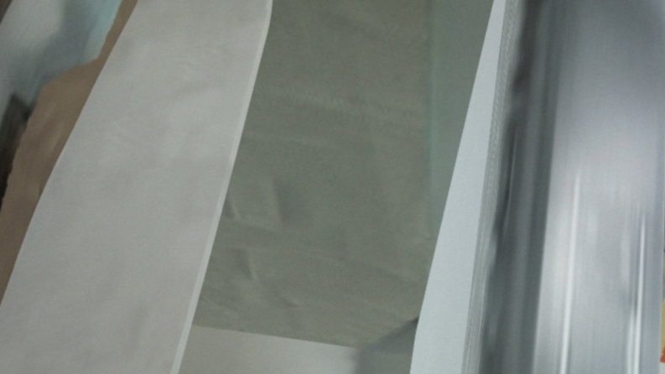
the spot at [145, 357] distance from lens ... 28 centimetres
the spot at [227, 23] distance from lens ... 37 centimetres
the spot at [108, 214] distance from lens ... 31 centimetres
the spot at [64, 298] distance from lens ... 28 centimetres
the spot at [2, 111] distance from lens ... 27 centimetres
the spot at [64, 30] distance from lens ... 30 centimetres
